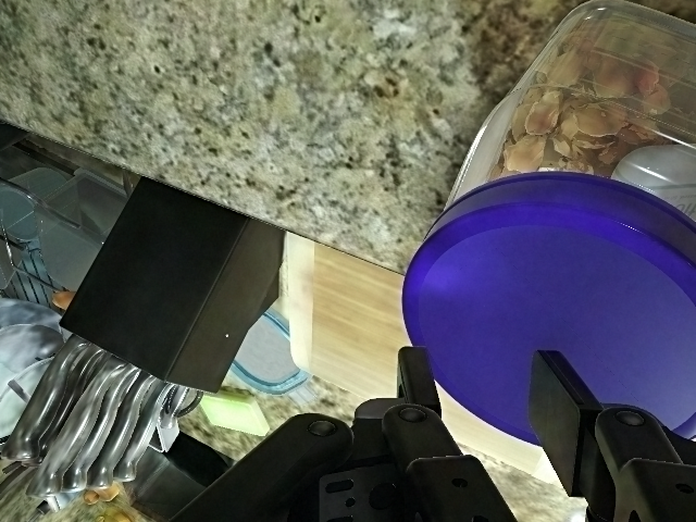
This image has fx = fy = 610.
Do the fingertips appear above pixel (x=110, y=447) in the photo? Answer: Yes.
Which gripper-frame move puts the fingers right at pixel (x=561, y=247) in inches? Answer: It needs 1.1 inches right, 1.3 inches up and 0.9 inches forward.
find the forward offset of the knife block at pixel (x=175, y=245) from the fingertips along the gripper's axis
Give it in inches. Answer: 15.3 inches in the pointing direction.
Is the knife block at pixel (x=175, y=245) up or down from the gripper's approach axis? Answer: In gripper coordinates, pointing straight at the knife block at pixel (x=175, y=245) requires the gripper to move down.
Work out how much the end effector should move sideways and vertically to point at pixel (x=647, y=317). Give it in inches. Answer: About 2.1 inches right and 0.5 inches up.
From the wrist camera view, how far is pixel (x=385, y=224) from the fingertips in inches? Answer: Pixel (x=385, y=224) is 11.1 inches away.
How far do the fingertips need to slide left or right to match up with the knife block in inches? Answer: Best guess: 8.1 inches left.
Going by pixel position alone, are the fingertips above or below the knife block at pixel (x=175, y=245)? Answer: In the picture, the fingertips are below the knife block at pixel (x=175, y=245).
